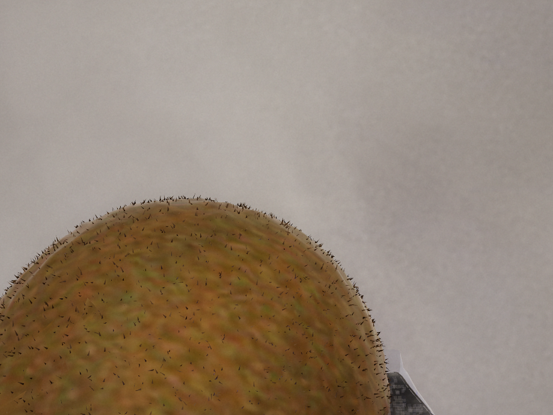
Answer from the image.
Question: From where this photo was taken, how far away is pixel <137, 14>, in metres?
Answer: roughly 0.184 m

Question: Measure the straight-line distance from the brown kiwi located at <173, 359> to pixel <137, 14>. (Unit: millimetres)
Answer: roughly 113 mm

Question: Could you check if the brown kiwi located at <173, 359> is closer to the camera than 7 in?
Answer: yes

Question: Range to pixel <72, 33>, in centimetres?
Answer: roughly 18.6 cm

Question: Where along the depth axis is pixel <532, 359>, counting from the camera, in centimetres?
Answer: roughly 18.0 cm

